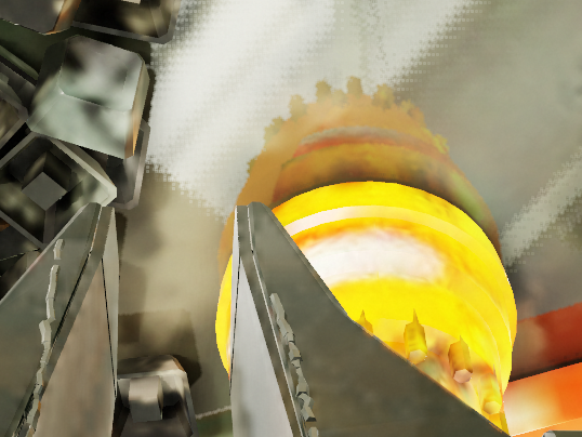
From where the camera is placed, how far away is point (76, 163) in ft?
0.816

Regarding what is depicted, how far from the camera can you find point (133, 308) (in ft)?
0.915

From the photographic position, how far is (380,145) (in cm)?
26.0

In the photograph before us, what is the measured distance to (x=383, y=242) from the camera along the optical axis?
0.250m

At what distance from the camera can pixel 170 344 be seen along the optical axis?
11.18 inches

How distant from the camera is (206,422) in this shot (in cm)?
29.5

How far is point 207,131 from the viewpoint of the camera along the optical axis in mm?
257

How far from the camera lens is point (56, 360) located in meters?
0.101

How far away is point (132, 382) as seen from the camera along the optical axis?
28.4cm

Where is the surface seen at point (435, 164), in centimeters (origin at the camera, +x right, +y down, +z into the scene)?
(2.5, -0.9, 26.2)
